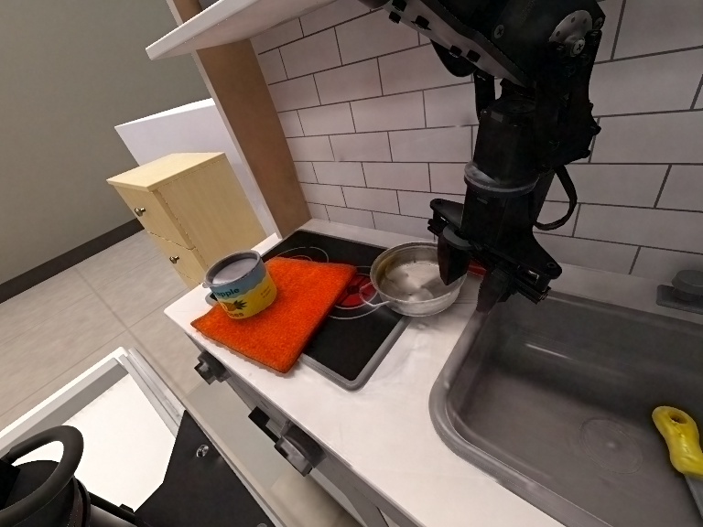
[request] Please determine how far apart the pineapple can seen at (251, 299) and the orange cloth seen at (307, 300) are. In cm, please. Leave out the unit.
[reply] 6.1
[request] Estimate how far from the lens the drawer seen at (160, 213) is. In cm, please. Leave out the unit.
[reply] 74.8
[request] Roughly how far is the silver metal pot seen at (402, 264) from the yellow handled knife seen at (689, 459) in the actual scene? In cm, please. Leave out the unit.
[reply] 26.2
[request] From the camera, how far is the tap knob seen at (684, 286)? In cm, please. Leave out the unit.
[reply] 23.4
